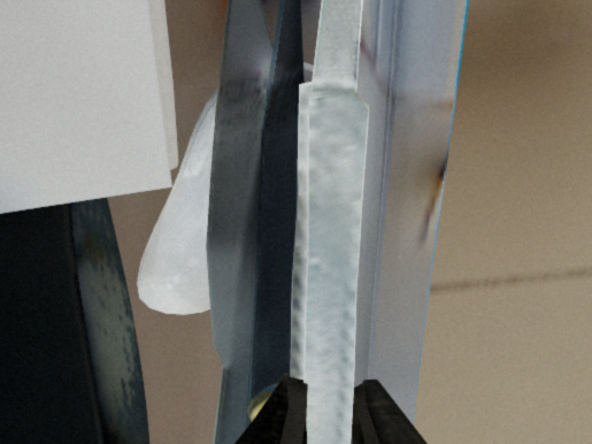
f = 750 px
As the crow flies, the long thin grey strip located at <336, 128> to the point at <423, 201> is 2.7 cm.
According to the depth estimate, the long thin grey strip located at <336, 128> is 10.9 cm from the camera.
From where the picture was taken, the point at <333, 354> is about 13.3 cm away.
